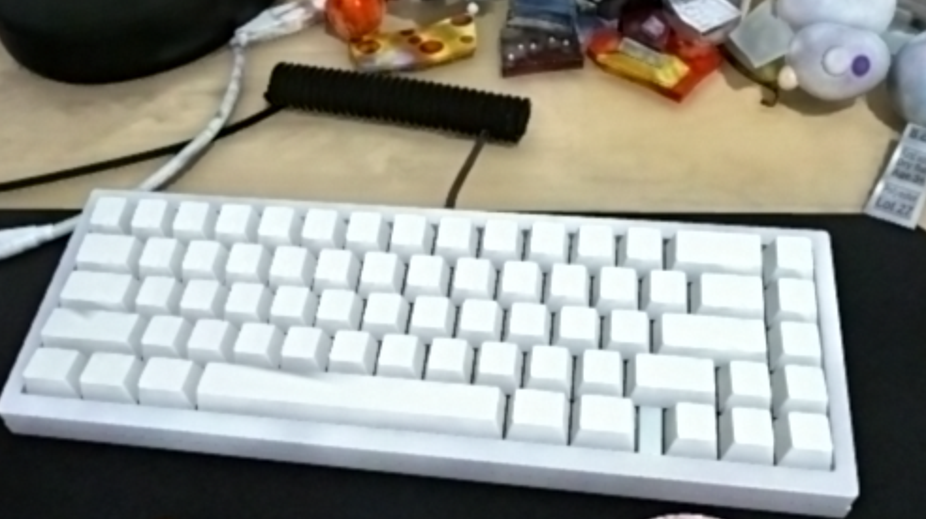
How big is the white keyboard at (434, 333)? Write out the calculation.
Physical size ≈ 31.3 cm
Edges: (45, 294), (844, 376)
Apparent size = √((844 − 45)² + (376 − 294)²) = 803 px
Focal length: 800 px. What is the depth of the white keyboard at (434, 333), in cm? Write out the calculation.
Depth = focal length × physical size ÷ apparent size = 800 × 31.3 ÷ 803 = 31.2 cm
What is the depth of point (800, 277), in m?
0.31
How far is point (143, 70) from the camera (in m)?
0.48
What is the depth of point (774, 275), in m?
0.31
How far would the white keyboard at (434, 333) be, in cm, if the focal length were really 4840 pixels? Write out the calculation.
Depth = focal length × physical size ÷ apparent size = 4840 × 31.3 ÷ 803 = 188.7 cm
